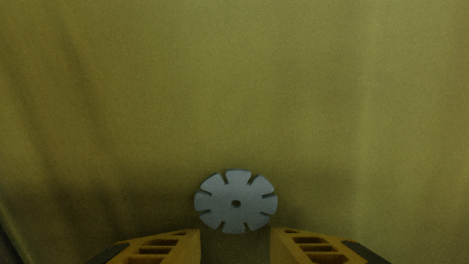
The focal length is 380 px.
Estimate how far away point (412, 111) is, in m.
0.133
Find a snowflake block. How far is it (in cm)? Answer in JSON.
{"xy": [238, 177], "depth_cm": 14.5}
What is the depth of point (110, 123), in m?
0.135
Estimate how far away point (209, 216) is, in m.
0.155
